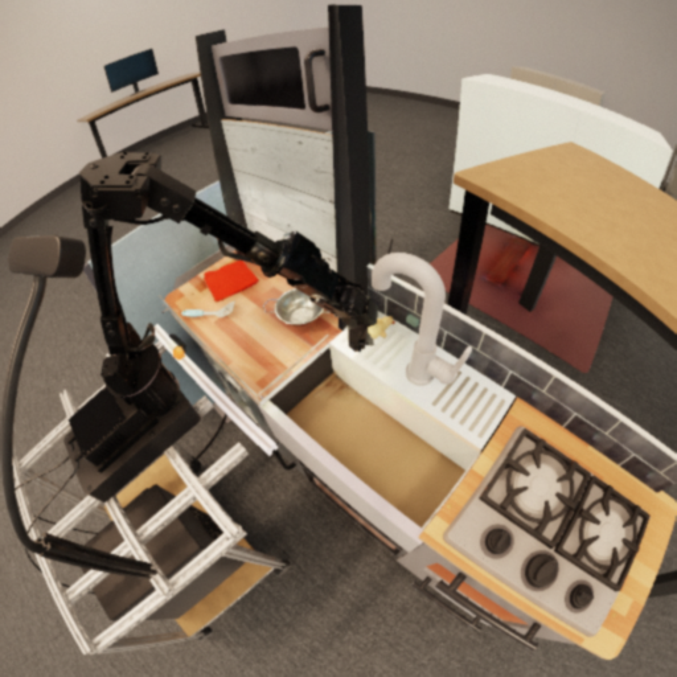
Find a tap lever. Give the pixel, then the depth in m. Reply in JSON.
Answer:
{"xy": [448, 369], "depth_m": 0.502}

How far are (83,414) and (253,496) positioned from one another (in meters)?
0.627

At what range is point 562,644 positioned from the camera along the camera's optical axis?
56.0cm

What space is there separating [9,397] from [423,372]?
0.516 metres

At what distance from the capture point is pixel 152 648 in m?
0.624

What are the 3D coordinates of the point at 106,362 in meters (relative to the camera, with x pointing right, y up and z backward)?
(-0.311, -0.033, -0.401)

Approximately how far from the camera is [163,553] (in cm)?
46.7

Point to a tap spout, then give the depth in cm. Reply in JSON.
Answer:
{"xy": [427, 271], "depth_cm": 40.7}

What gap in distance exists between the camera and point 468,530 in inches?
15.42

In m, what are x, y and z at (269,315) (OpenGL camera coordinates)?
(-0.136, 0.045, -0.678)

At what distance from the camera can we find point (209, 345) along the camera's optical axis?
63.9 cm

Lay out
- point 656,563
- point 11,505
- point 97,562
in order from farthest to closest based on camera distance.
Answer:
1. point 656,563
2. point 97,562
3. point 11,505

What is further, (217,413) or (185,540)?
(217,413)

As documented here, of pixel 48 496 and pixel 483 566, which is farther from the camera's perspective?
pixel 48 496

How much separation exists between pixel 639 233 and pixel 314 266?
65.3cm

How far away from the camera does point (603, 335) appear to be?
1.217 metres

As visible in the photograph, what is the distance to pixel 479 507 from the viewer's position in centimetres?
41.1

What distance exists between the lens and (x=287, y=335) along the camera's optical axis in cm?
64.2

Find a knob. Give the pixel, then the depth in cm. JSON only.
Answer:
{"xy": [537, 570], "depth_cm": 32.8}

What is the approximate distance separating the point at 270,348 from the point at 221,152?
1.313 feet
